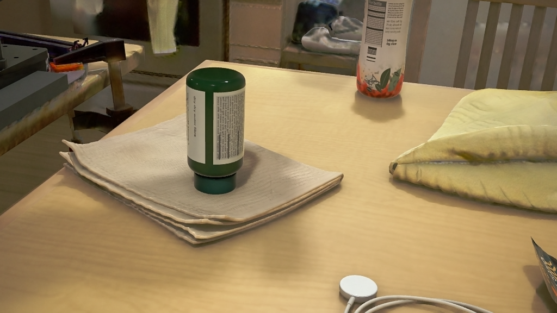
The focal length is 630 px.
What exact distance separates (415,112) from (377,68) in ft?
0.26

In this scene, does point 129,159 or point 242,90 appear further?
point 129,159

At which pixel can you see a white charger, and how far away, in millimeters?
[367, 290], 448 millimeters

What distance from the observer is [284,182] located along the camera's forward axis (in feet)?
1.92

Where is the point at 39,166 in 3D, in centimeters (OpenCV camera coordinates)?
(-90.2, 3.6, 235.9)

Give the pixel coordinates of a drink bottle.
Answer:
[390, 37]

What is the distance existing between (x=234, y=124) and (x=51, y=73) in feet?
1.07

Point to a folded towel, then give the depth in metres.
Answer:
(165,176), 0.581 metres

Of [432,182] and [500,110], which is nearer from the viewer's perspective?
[432,182]

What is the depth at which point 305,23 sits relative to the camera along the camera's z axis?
2493mm

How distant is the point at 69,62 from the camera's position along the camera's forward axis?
2.738 ft

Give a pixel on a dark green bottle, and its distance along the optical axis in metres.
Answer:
[226, 111], 0.516 metres

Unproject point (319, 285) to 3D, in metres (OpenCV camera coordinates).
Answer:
(0.030, 0.096, 0.463)

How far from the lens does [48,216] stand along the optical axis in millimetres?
537

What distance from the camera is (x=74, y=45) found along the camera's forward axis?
847mm

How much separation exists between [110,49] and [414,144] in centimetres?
43.1

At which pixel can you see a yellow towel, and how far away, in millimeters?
[511,138], 582 millimeters

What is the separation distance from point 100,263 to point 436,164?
0.32m

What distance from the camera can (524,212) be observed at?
58.1cm

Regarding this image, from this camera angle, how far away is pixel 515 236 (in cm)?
54.0

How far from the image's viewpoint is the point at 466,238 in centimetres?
53.4

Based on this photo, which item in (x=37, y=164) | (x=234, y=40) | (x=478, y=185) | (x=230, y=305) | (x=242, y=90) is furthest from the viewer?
(x=234, y=40)

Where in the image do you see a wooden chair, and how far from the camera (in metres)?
(533, 45), 1.338 metres
